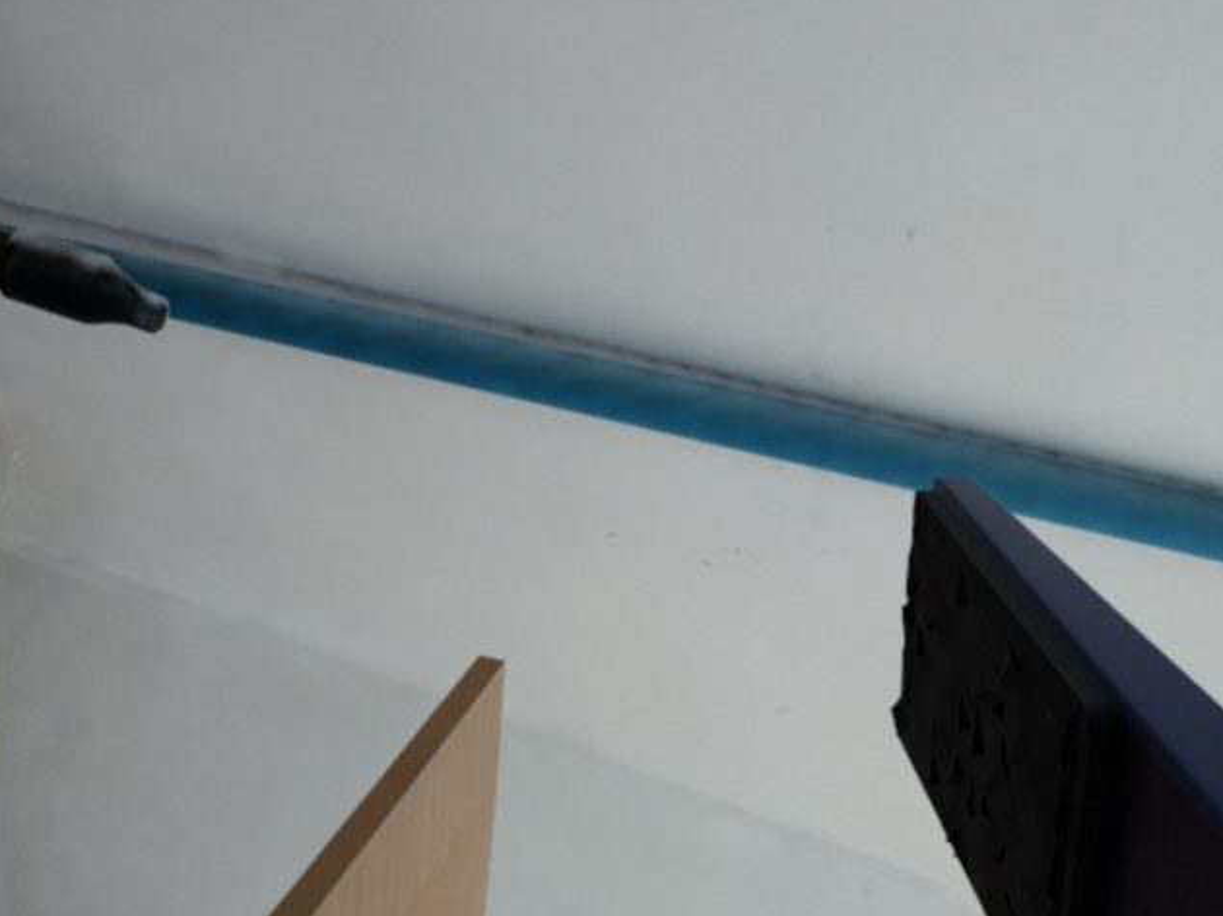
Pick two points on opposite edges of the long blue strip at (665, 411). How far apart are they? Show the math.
Physical size ≈ 2.2 cm
Edges: (661, 432), (674, 374)
Size in pixels = sqrt((674 - 661)^2 + (432 - 374)^2) = 59 px
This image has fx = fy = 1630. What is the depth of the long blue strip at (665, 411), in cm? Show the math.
Distance = focal length * physical size / size in pixels = 1630 * 2.2 / 59 = 60.8 cm
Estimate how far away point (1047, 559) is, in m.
0.13
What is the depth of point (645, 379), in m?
0.62
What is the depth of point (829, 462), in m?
0.60
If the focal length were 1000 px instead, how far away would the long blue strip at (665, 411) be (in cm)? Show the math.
Distance = focal length * physical size / size in pixels = 1000 * 2.2 / 59 = 37.3 cm
